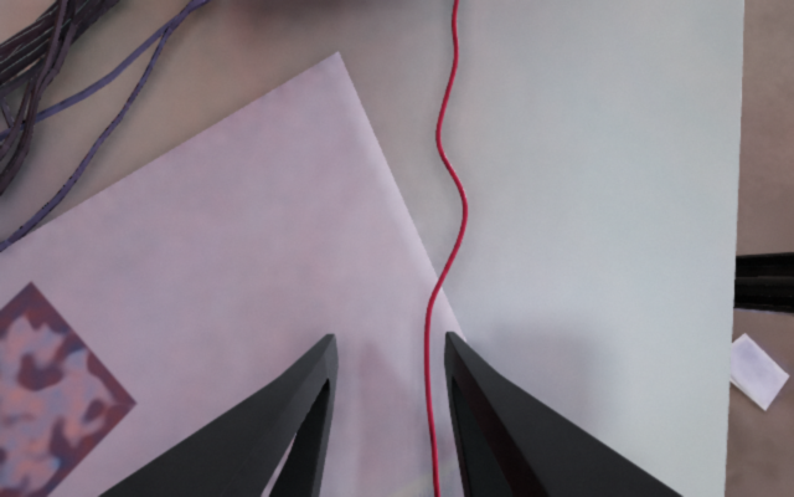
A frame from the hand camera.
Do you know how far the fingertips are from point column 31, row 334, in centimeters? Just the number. 14.8
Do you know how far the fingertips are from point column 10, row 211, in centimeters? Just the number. 17.2
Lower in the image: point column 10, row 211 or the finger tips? the finger tips
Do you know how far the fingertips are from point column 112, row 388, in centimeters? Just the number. 11.7
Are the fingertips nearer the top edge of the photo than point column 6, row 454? yes
